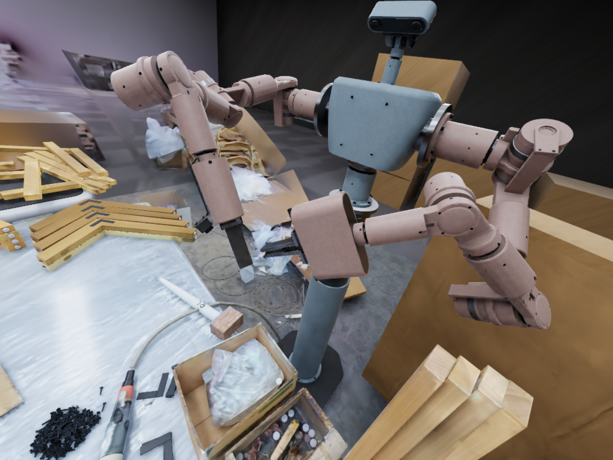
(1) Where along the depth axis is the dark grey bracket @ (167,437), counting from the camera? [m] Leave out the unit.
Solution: 0.546
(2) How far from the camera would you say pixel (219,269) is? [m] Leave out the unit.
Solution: 2.086
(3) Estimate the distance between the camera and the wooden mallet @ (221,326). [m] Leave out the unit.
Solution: 0.756
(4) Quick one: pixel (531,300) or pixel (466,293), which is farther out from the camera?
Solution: pixel (466,293)
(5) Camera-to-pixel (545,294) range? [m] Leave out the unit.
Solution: 0.622
